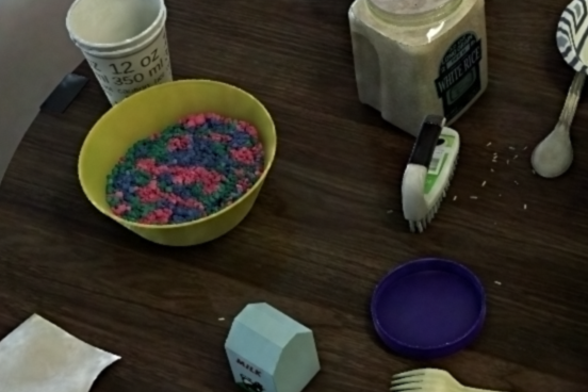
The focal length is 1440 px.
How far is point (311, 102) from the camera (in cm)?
138.8
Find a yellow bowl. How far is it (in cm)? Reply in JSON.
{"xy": [203, 99], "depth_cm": 133.5}
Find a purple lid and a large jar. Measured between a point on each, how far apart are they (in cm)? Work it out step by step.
Purple lid: pixel (410, 308), depth ~ 120.9 cm
Large jar: pixel (401, 21), depth ~ 124.9 cm
Offset across the image ~ 24.4 cm
Depth offset = 124.9 - 120.9 = 4.0 cm
Total distance = sqrt(offset across the image**2 + depth offset**2) = sqrt(24.4**2 + 4.0**2) = 24.7 cm
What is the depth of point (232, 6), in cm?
149.3
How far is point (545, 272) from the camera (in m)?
1.23
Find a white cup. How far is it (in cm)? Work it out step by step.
Location: (118, 34)
Edge pixels: (84, 54), (165, 20)
Apparent span = sqrt((165 - 84)**2 + (54 - 20)**2) = 88 px
Real span ~ 8.0 cm
Distance from the camera = focal length * real span / apparent span = 1440 * 8.0 / 88 = 130.9 cm
